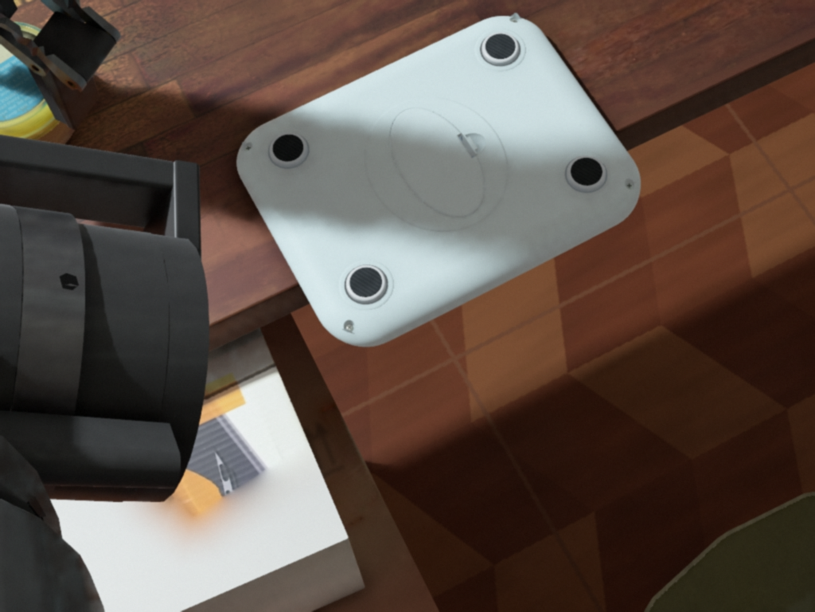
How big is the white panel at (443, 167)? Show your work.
Physical span ≈ 6.0 cm
Endpoints: (390, 129), (483, 196)
Apparent span = √((483 − 390)² + (196 − 129)²) = 115 px
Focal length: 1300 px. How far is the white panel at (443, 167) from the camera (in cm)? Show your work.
Depth = focal length × physical span / apparent span = 1300 × 6.0 / 115 = 67.8 cm
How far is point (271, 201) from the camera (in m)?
0.653
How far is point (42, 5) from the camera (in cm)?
72.6
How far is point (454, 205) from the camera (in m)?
0.645
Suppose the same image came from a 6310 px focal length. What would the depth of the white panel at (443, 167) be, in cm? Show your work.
Depth = focal length × physical span / apparent span = 6310 × 6.0 / 115 = 329.2 cm
